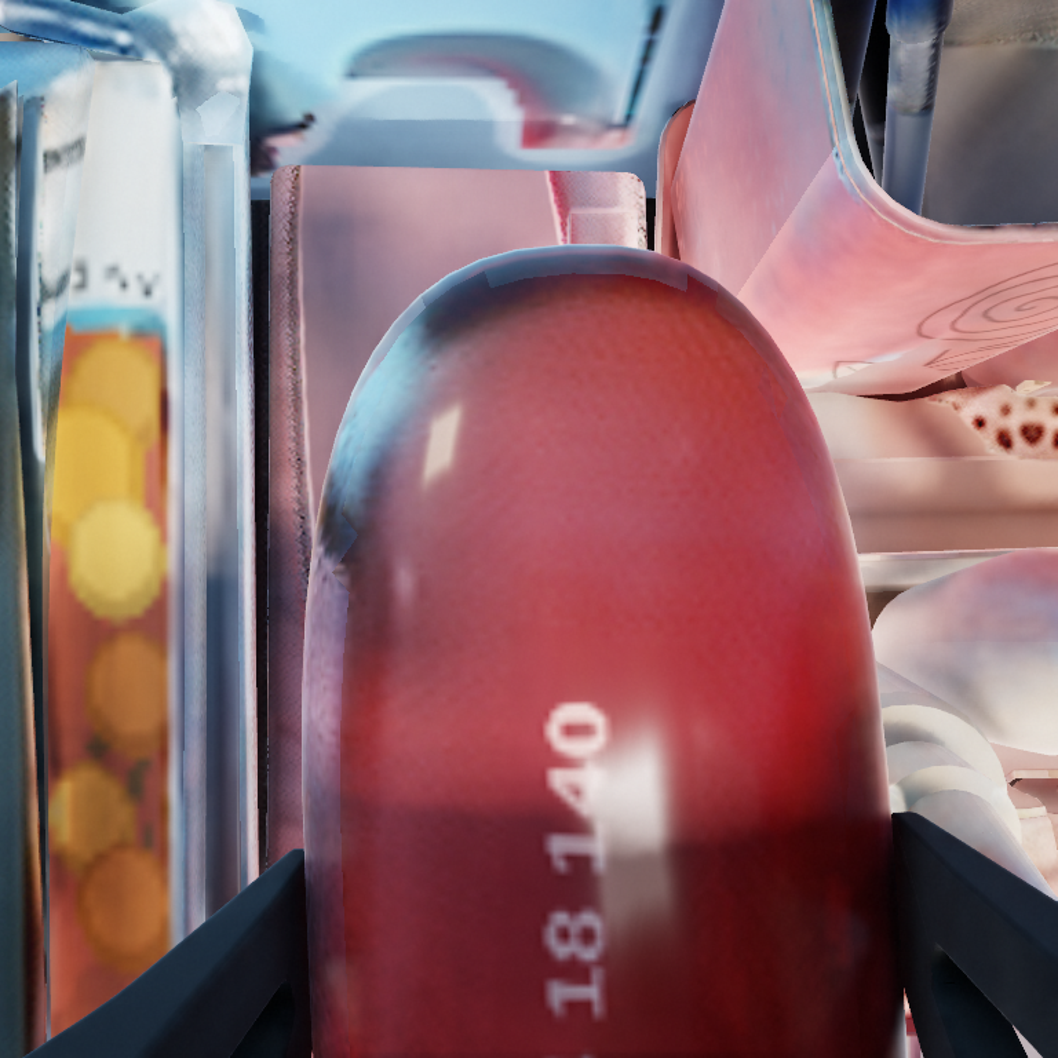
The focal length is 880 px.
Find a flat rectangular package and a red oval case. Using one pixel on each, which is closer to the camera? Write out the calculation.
Flat rectangular package: at (150, 517), depth ≈ 17.2 cm
Red oval case: at (586, 678), depth ≈ 8.9 cm
Compare the depths: 8.9 < 17.2
Closer to the camera: red oval case
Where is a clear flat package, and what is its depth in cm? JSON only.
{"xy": [239, 624], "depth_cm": 18.1}
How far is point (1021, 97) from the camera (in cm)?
19.2
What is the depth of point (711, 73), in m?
0.178
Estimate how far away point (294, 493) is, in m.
0.217
